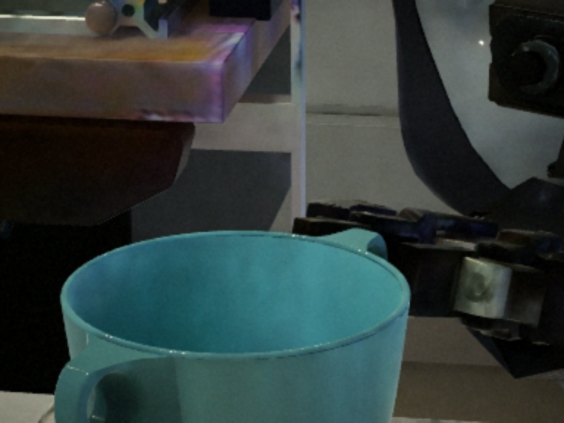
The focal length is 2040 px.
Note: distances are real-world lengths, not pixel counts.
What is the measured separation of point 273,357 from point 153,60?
0.436m

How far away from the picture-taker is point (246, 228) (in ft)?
5.690

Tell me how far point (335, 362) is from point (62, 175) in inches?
18.19

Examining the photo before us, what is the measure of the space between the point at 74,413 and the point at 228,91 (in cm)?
45.3

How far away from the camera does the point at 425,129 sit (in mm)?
880

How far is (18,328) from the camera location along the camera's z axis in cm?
133.2

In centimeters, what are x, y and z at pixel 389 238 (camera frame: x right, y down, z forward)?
(3.6, 0.9, 68.8)

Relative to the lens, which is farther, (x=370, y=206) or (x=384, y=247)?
(x=370, y=206)

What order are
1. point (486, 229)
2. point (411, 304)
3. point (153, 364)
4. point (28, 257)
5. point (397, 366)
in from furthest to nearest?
point (28, 257) → point (486, 229) → point (411, 304) → point (397, 366) → point (153, 364)

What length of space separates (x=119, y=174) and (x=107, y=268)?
377 mm

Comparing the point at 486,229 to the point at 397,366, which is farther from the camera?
the point at 486,229

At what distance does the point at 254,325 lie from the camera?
24.75 inches

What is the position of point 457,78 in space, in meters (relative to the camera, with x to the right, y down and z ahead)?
(0.075, -0.057, 0.873)

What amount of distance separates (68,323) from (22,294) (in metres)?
0.768

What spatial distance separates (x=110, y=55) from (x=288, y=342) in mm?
362

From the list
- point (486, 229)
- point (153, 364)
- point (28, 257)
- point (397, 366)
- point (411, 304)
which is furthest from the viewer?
point (28, 257)

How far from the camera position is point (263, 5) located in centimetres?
102.5

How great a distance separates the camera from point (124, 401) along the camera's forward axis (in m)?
0.541

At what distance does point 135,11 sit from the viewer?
3.238 feet

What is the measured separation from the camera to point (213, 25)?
1.013 meters

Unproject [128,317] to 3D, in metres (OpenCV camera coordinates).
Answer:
(-0.046, 0.032, 0.614)

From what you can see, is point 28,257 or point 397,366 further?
point 28,257

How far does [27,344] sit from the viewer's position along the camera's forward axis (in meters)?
1.334
